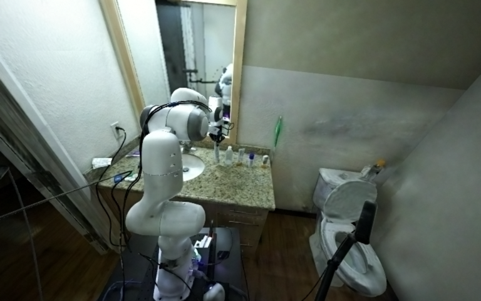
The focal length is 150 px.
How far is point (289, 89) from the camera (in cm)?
106.3
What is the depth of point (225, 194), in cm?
97.4
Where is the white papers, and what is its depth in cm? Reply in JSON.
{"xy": [98, 163], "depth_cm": 95.8}
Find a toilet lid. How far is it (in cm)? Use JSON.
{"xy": [347, 205], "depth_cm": 125.0}
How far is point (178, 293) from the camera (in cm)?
58.9
